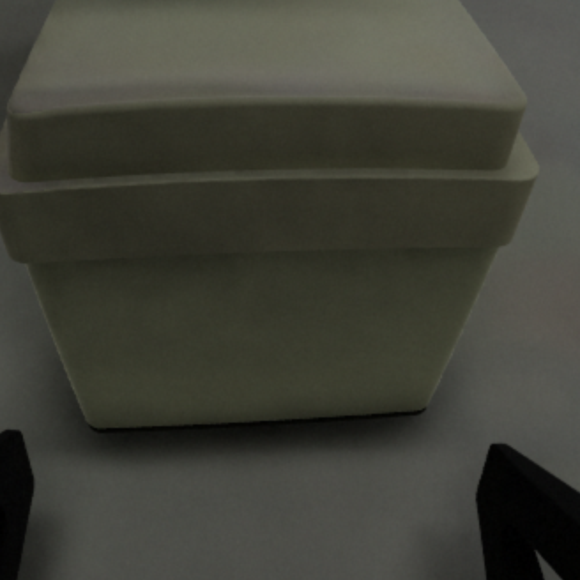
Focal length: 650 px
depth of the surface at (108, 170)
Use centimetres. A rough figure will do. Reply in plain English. 9 centimetres, roughly.
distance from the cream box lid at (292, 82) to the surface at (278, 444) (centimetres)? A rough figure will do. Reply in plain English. Straight line: 9 centimetres.
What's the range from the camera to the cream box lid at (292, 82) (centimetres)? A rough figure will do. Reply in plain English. Approximately 9 centimetres.
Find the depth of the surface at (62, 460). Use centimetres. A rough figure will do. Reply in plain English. Roughly 14 centimetres.
